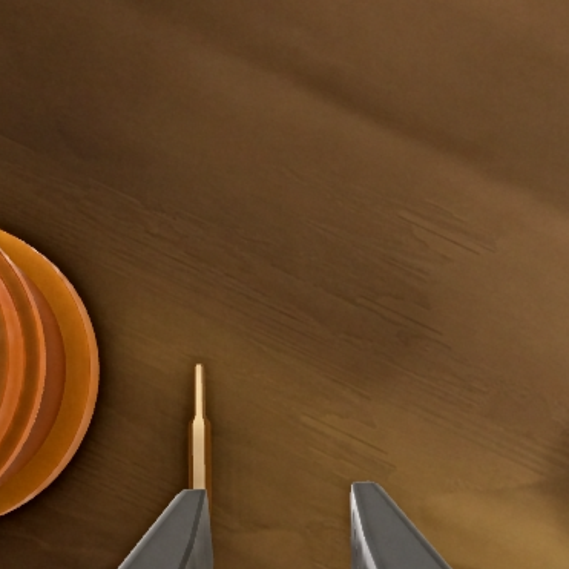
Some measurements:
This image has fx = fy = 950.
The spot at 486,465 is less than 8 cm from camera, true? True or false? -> false
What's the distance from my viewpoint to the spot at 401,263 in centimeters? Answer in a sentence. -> From the lens, the spot at 401,263 is about 17.8 cm away.
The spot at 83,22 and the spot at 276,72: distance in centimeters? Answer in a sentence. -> The vector from the spot at 83,22 to the spot at 276,72 has a length of 3.9 cm.
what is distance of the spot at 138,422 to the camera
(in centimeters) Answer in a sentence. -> Measured from the camera, the spot at 138,422 is 17.4 cm away.
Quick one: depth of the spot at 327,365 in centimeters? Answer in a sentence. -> Along the camera's viewing axis, the spot at 327,365 is 17.5 cm out.
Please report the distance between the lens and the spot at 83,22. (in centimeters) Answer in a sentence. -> From where the picture was taken, the spot at 83,22 is about 18.5 cm away.
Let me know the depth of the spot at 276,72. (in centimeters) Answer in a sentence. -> The camera is separated from the spot at 276,72 by 18.3 cm.
